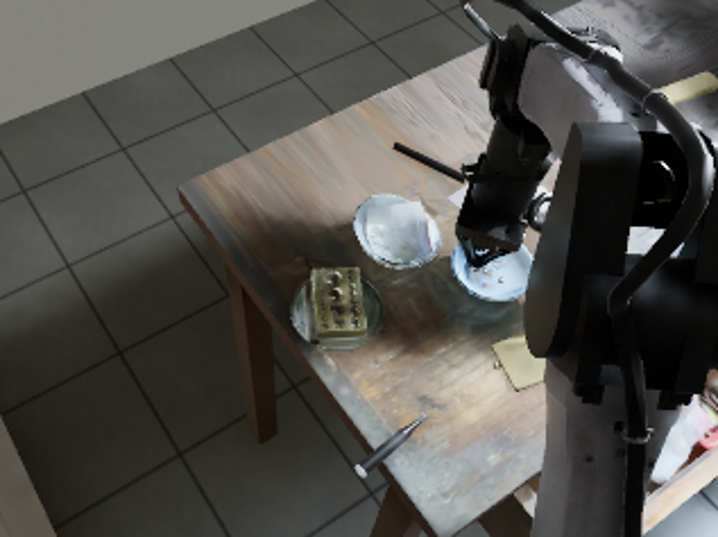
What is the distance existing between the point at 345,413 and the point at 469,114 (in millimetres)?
460

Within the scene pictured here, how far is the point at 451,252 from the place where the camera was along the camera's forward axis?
795 millimetres

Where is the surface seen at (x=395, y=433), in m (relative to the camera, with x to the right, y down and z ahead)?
(0.035, 0.158, 0.648)

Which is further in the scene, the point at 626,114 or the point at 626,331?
the point at 626,114

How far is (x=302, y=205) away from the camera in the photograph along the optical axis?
2.689 feet

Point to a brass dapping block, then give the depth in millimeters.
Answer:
(327, 297), 720 millimeters

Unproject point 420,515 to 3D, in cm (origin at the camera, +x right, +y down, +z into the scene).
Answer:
(5.7, 22.8, 62.2)

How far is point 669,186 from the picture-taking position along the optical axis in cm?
35.3

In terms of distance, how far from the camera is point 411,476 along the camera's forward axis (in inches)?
25.05

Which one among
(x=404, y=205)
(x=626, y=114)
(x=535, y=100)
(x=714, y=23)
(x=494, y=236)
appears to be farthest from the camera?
(x=714, y=23)

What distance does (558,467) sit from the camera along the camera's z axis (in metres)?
0.393

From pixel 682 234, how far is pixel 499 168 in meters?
0.336

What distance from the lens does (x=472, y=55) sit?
1.002m

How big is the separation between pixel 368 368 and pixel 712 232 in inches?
15.83

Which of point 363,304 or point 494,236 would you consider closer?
point 494,236

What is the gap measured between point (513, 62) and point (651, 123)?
0.189 meters

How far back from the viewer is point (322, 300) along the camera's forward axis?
718 mm

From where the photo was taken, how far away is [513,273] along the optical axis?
2.536ft
